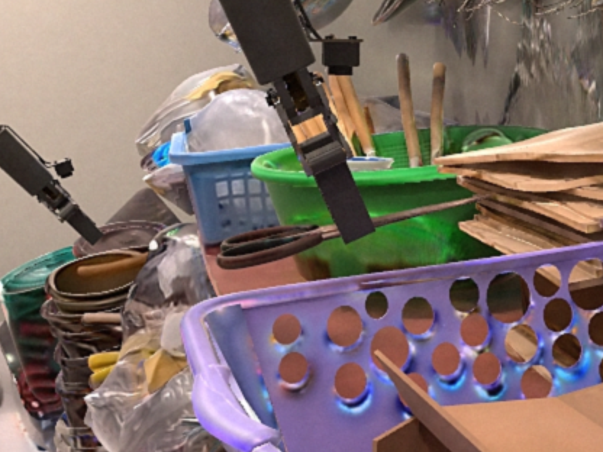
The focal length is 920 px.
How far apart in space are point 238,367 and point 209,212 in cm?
73.7

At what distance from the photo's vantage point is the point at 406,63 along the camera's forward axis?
48.36 inches

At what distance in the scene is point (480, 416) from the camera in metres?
0.42

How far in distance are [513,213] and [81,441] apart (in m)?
1.61

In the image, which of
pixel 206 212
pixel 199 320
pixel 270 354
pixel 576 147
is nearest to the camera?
pixel 199 320

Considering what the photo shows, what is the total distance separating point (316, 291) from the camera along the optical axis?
53.2cm

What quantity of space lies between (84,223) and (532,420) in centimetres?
101.1

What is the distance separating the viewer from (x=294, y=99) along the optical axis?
1.968 feet

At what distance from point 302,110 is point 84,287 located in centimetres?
161.3

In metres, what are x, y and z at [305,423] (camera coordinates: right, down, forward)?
(0.002, 0.116, 0.537)

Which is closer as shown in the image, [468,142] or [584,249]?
[584,249]

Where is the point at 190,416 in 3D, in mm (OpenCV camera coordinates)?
(-180, 311, 1511)

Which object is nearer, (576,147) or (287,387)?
(287,387)

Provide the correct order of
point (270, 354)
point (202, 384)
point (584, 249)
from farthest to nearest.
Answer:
point (584, 249) > point (270, 354) > point (202, 384)

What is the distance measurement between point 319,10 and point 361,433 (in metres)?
0.73

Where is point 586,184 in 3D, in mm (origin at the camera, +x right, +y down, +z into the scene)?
(203, -30, 643)

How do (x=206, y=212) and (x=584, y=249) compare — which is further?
(x=206, y=212)

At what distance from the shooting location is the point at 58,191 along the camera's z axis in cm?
132.0

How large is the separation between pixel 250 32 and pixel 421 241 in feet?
1.23

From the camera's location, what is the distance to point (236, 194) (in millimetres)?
1239

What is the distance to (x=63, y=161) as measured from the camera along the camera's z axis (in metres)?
1.35

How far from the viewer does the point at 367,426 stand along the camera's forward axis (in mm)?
548

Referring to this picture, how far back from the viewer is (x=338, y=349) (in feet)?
1.77
